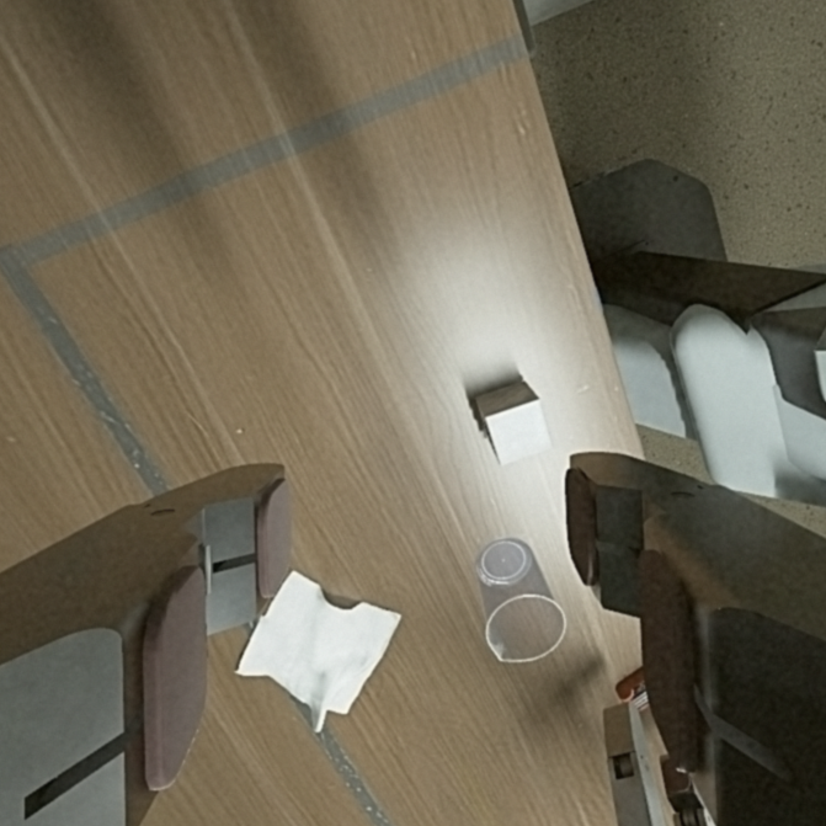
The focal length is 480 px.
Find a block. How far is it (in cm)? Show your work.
Position in the image: (522, 433)
Opposite edges: (503, 387), (526, 456)
Size in pixels = sqrt((526 - 503)^2 + (456 - 387)^2) = 73 px
Physical size: about 7.0 cm
Distance = focal length * physical size / size in pixels = 480 * 7.0 / 73 = 46.0 cm
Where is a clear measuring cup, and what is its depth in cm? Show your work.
Position in the image: (506, 570)
Opposite edges: (483, 615), (546, 583)
Size in pixels = sqrt((546 - 483)^2 + (615 - 583)^2) = 71 px
Physical size: about 6.8 cm
Distance = focal length * physical size / size in pixels = 480 * 6.8 / 71 = 46.0 cm
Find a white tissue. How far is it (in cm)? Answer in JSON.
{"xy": [281, 641], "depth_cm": 53.1}
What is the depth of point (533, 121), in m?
0.420
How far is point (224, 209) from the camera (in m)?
0.417
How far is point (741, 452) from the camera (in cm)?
71.5
